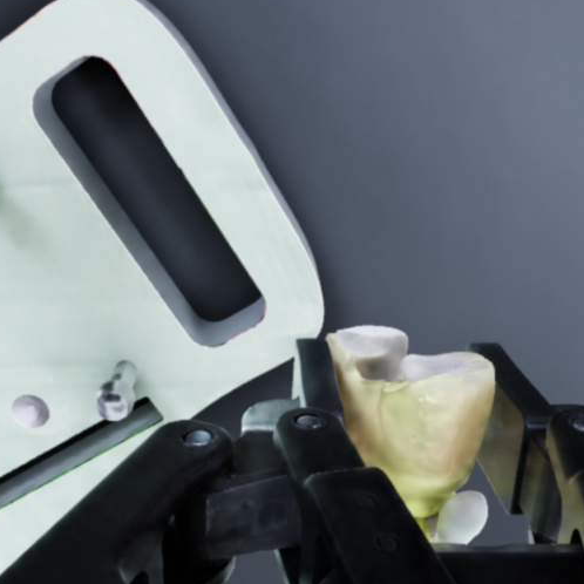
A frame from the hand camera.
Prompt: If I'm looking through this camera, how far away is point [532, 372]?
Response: 27.6 cm

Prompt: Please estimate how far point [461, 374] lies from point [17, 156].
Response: 14.9 cm

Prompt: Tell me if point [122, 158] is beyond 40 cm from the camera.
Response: nope

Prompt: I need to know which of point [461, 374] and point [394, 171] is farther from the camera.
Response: point [394, 171]

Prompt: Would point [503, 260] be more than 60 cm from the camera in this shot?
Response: nope

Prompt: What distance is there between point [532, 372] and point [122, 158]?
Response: 16.5 cm

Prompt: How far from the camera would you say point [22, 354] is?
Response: 24.2 cm

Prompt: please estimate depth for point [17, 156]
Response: 22.0 cm

